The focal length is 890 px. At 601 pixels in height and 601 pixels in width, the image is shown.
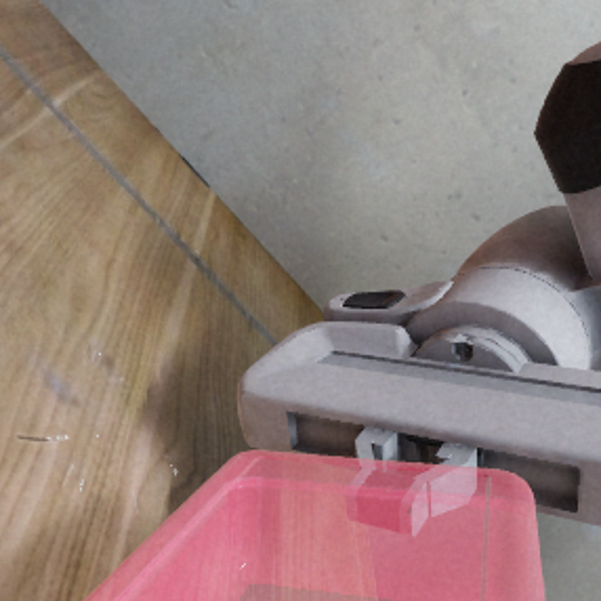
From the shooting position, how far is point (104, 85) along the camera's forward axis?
0.884m

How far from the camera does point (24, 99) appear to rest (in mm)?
668

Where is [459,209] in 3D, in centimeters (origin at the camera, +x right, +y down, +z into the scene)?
(16.4, -9.7, 99.6)

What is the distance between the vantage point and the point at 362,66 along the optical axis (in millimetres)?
936

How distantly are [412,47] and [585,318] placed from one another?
0.516 metres

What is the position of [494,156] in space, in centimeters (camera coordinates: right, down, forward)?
(19.6, -14.8, 97.7)

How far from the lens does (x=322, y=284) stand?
3.349 feet

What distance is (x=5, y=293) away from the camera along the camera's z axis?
1.498 ft

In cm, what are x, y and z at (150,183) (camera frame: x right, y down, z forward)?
(-13.7, -10.5, 79.9)

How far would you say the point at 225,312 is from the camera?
0.743 metres

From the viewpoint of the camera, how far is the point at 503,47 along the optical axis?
93.7cm

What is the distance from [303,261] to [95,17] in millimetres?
341

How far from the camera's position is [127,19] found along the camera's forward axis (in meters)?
0.906

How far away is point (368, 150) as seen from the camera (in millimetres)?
968
